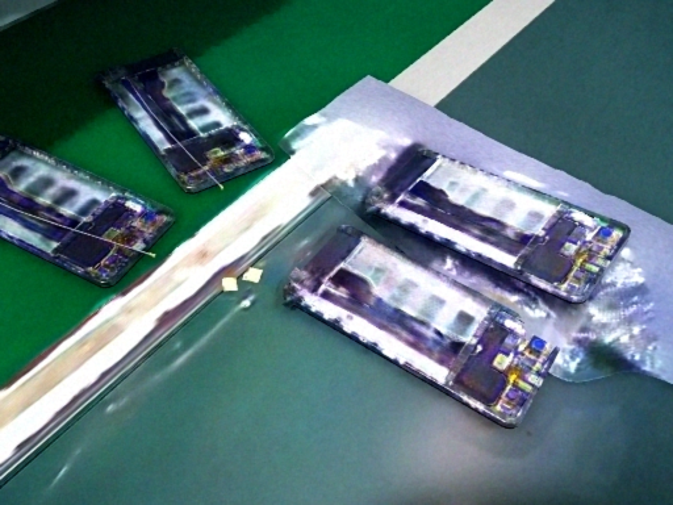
> Sanity check: how long is the rectangular electronic assembly located at (489, 380) really?
[A] 32.7cm
[B] 16.3cm
B
> Depth reading at the rectangular electronic assembly located at (489, 380)?
[A] 42.7cm
[B] 81.3cm
[C] 22.5cm
A
